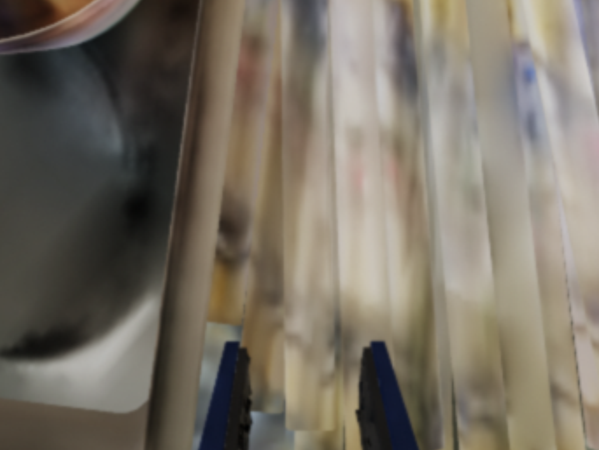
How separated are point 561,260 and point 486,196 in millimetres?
37

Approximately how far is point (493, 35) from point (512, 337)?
4.34 inches

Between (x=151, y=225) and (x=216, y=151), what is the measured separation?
0.225 ft

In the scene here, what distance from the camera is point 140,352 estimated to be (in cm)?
19.6

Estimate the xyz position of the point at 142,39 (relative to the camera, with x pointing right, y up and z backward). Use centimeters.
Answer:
(-6.5, 7.7, -20.2)

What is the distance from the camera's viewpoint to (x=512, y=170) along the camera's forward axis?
0.182 meters

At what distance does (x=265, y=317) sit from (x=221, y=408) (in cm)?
7.7

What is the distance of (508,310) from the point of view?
180mm

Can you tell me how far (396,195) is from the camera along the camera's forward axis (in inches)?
6.99

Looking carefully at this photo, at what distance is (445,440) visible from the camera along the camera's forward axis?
7.31 inches

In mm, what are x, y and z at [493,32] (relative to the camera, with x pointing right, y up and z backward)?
(73, 73, -185)

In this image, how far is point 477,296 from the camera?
18.1cm

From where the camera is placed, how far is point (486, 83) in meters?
0.184

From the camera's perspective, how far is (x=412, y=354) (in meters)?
0.176

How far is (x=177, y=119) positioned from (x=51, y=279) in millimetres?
80

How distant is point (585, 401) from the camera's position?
18.7 centimetres

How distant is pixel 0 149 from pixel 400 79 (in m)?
0.162

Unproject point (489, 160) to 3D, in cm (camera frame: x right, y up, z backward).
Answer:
(6.9, 2.4, -18.3)
